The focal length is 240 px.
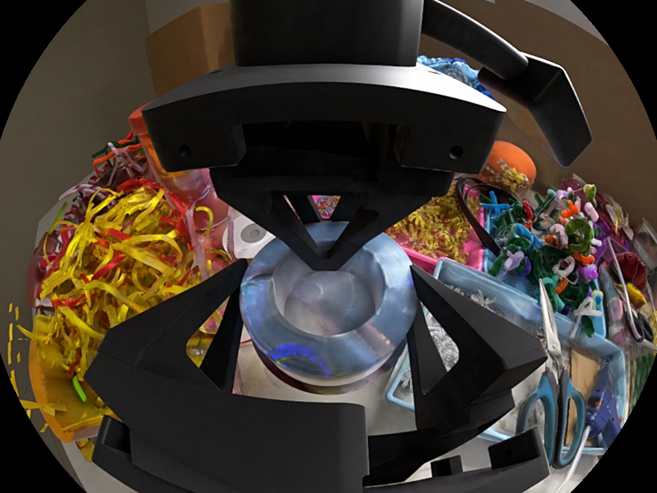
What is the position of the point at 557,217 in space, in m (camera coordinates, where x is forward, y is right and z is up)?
(0.213, 0.307, 0.039)

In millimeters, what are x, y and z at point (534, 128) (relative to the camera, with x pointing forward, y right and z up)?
(59, 79, 45)

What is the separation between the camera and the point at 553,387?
0.110 meters

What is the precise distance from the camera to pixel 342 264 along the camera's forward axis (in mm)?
120

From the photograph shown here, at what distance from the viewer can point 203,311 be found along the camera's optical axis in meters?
0.071

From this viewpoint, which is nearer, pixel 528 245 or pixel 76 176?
pixel 528 245

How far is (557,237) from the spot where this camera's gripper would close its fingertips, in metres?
0.290

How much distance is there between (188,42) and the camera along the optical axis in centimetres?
32.7

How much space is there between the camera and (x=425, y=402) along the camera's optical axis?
76mm

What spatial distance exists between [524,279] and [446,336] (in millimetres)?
151

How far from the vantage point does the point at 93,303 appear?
0.440 feet

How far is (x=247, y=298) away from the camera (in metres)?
0.096

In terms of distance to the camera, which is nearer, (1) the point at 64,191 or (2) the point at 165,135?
(2) the point at 165,135

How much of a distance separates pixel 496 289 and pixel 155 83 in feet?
3.001

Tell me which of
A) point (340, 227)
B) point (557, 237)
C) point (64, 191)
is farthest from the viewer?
point (64, 191)

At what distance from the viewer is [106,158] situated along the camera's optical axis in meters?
0.194

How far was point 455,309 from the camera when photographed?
64 millimetres

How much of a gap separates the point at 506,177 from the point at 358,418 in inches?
14.30

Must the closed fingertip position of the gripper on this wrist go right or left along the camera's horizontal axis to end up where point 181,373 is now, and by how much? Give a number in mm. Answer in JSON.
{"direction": "left", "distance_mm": 42}

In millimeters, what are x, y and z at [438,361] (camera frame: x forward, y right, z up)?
(88, 48, -50)

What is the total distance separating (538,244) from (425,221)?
151 mm

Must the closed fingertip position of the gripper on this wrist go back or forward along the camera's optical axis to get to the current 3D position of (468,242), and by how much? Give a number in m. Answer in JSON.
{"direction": "forward", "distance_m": 0.141}

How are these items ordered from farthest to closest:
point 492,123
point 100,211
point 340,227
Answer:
point 100,211, point 340,227, point 492,123

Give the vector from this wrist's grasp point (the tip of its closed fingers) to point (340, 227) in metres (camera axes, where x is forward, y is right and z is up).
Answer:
(0.009, 0.008, 0.021)

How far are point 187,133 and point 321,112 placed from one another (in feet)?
0.071

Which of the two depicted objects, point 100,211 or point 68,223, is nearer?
point 68,223

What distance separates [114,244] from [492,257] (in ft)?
1.308
